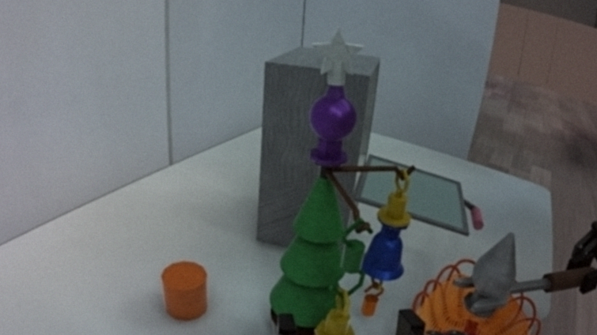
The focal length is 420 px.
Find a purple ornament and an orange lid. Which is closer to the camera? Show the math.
Purple ornament: pixel (338, 118), depth ≈ 25.3 cm
Orange lid: pixel (189, 284), depth ≈ 36.6 cm
Depths: 25.3 < 36.6
Closer: purple ornament
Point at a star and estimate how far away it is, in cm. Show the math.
Location: (338, 64)
Edges: (317, 42), (351, 70)
Size in pixels = √((351 - 317)² + (70 - 42)²) = 44 px
Real size ≈ 2.8 cm
Distance from the camera = focal length · real size / size in pixels = 420 · 2.8 / 44 = 26.7 cm
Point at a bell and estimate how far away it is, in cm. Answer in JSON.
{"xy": [375, 266], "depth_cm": 32.7}
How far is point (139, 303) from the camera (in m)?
0.397
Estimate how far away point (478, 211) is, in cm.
44.4
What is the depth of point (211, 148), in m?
0.752
